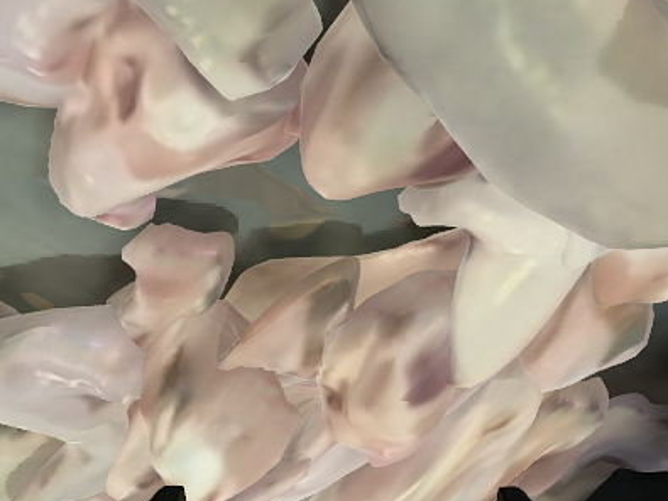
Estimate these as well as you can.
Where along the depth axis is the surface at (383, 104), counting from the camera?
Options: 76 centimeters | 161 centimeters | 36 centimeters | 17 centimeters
17 centimeters
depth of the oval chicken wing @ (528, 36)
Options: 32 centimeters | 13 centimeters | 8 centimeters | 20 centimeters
13 centimeters
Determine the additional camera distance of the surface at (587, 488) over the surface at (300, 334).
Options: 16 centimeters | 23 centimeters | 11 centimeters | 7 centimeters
16 centimeters
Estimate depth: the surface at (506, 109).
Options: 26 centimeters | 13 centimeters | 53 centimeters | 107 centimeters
13 centimeters
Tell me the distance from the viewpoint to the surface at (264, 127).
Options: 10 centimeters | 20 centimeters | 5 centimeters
20 centimeters
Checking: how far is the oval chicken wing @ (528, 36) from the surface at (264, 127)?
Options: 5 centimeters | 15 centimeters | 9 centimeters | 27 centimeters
9 centimeters
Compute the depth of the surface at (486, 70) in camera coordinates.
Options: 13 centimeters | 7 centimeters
13 centimeters
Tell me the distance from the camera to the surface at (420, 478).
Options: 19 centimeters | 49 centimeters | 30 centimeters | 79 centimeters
30 centimeters
